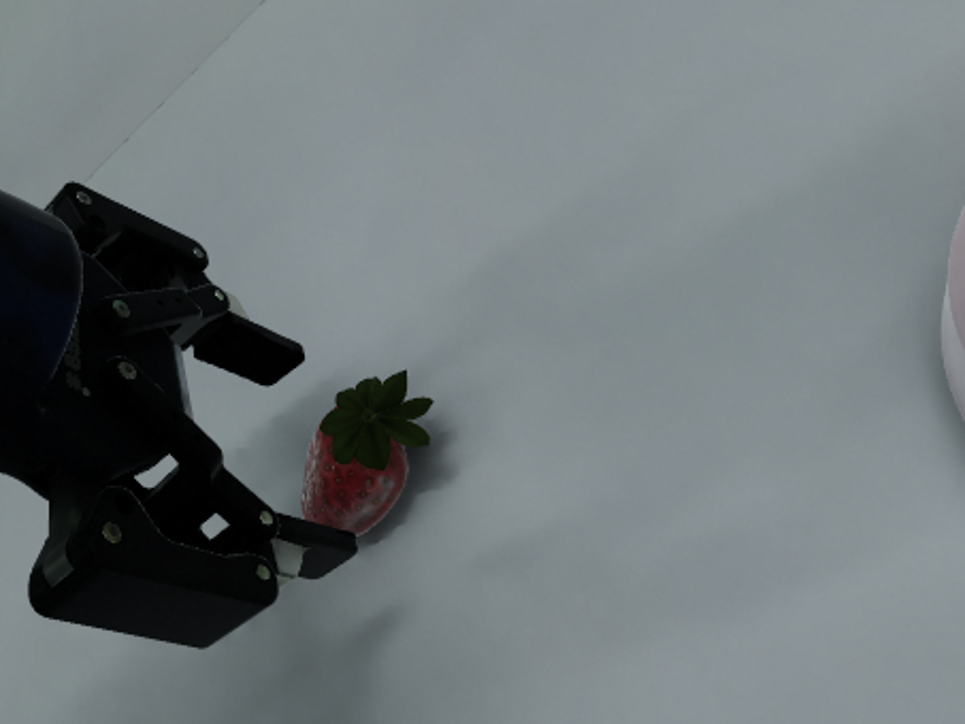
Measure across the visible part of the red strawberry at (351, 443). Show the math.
True span ≈ 3.8 cm
Edge pixels: (317, 423), (406, 475)
Apparent span = √((406 − 317)² + (475 − 423)²) = 103 px
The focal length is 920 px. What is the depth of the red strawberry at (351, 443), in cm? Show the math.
Depth = focal length × true span ÷ apparent span = 920 × 3.8 ÷ 103 = 33.9 cm
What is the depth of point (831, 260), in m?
0.27
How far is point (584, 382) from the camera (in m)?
0.31
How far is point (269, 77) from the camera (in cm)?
52.3
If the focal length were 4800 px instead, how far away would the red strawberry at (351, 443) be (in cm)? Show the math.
Depth = focal length × true span ÷ apparent span = 4800 × 3.8 ÷ 103 = 177.1 cm
